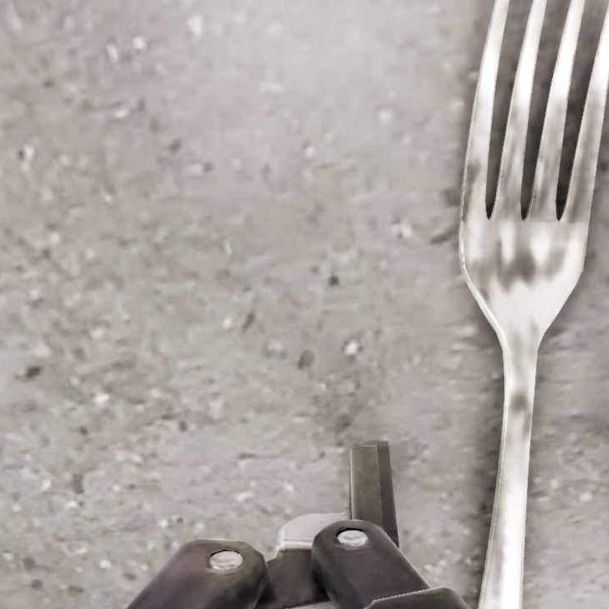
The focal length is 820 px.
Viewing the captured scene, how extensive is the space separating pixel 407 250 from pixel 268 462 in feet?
0.181

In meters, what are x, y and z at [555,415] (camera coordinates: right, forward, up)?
(0.054, 0.172, -0.024)

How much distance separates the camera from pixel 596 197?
6.34 inches

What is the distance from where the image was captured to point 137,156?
0.540 feet

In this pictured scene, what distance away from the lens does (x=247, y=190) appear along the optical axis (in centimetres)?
16.5

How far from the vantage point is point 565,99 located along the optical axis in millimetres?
149

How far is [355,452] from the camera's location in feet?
0.514

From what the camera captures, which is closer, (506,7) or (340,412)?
(506,7)

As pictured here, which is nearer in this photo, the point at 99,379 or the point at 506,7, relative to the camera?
the point at 506,7

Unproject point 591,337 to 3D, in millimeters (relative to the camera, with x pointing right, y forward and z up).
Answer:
(60, 168, -7)

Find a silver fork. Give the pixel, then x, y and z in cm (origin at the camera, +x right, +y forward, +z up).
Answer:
(550, 257), at (4.9, 16.1, 0.9)

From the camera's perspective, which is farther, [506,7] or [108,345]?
[108,345]

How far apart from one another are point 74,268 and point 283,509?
0.068 metres

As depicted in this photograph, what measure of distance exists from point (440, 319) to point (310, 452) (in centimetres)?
4.1

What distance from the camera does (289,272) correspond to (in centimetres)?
16.8

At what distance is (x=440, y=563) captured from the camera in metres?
0.181

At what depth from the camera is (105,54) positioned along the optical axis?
16.1 cm

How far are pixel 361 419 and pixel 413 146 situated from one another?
0.058m
